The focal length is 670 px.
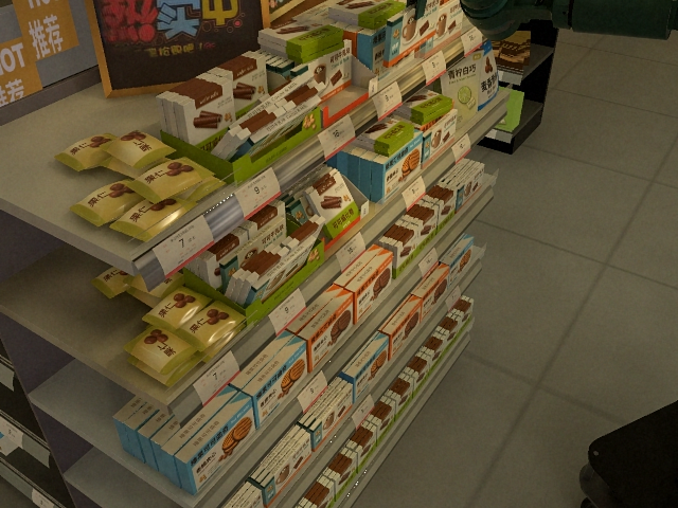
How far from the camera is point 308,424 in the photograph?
4.930 ft

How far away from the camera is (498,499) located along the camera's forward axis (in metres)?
1.98

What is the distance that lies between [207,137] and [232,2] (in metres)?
0.32

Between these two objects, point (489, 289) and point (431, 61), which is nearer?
point (431, 61)

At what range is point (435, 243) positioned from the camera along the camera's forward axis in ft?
5.62

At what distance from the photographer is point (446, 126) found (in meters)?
1.52

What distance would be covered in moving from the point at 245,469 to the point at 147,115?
64.7cm

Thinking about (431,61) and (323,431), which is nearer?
(431,61)

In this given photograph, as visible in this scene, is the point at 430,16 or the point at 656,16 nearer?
the point at 656,16

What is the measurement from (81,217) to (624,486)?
4.518ft

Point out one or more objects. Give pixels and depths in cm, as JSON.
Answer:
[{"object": "shelf price rail", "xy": [149, 266], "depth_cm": 82.0}, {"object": "yellow-green snack pack", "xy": [211, 330], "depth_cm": 102.0}]

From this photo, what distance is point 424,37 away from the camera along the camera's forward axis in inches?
46.78

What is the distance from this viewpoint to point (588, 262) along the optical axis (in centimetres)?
284.8

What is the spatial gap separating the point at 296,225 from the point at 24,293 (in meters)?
0.49

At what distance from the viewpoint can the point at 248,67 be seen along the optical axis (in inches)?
40.54

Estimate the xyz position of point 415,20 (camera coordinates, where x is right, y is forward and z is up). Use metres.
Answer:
(0.130, 1.133, 0.395)

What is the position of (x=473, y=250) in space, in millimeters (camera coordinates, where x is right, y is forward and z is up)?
(427, 2137, 12)

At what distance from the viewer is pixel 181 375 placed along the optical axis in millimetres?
1000
